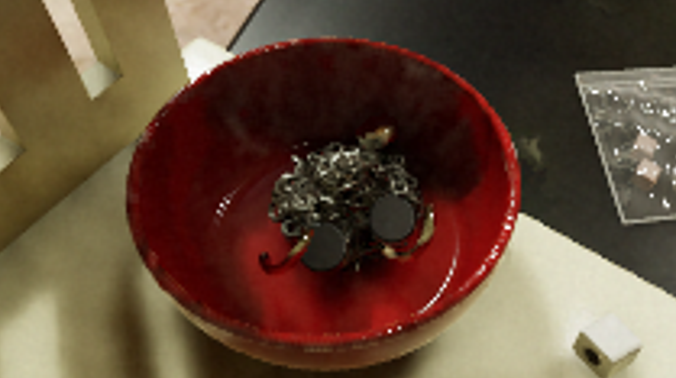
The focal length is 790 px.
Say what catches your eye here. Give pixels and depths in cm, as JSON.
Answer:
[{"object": "small clear bag", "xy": [651, 101], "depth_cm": 44.1}]

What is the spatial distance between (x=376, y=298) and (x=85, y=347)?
9.7 cm

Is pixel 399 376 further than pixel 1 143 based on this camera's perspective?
No

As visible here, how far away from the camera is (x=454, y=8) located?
1.692 ft

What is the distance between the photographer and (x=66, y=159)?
316 mm

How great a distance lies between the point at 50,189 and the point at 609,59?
1.081ft

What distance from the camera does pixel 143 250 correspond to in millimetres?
254

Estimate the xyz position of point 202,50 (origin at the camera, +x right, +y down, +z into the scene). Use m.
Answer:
(-0.055, -0.059, 0.368)

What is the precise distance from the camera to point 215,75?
297 mm

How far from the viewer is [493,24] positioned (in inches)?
19.91

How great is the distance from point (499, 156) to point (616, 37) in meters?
0.266

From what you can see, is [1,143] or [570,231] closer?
[1,143]

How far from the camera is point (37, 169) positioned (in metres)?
0.307

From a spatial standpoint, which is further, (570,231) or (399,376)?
(570,231)

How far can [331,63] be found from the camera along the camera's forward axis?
1.018 ft

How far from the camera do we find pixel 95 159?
1.077 feet

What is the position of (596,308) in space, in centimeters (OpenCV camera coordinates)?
(9.6, 4.4, 28.0)

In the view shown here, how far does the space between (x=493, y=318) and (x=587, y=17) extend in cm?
29.7
